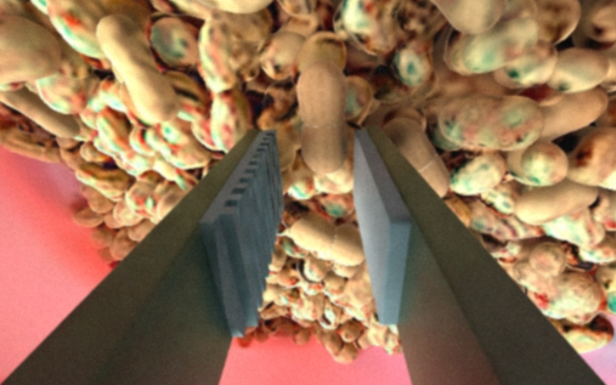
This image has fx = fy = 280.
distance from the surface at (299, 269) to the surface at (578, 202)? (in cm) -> 11.1 cm.
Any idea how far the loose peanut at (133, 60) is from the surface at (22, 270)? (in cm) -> 19.6 cm.
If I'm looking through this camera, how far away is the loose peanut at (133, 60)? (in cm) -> 7.8 cm.
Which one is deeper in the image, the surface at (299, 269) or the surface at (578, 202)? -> The surface at (299, 269).
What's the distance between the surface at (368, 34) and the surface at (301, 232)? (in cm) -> 6.4 cm.
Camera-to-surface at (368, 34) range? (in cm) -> 7.6 cm.
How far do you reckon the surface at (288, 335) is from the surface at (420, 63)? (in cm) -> 23.4 cm.
